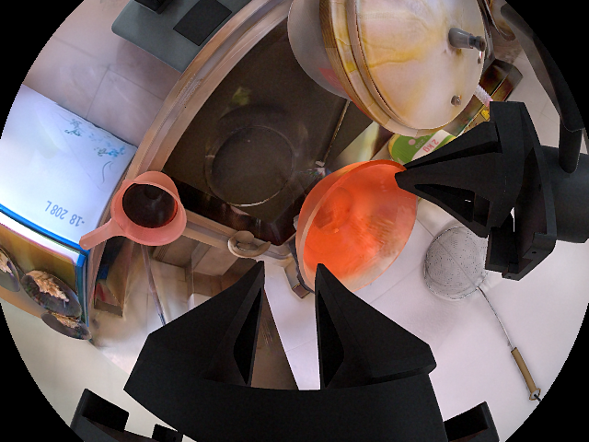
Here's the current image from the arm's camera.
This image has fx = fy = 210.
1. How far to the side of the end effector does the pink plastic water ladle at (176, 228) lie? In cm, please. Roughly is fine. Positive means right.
-24
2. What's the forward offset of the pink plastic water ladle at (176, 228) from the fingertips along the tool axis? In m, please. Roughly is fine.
0.24
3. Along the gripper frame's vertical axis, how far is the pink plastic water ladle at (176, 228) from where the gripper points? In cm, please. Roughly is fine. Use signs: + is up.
-12
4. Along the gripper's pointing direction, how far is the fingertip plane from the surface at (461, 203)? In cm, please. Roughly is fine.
2
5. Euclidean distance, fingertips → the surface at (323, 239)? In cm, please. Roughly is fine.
8
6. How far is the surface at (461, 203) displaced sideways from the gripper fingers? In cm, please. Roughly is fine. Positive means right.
+12
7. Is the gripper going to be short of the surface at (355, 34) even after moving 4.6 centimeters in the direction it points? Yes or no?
yes
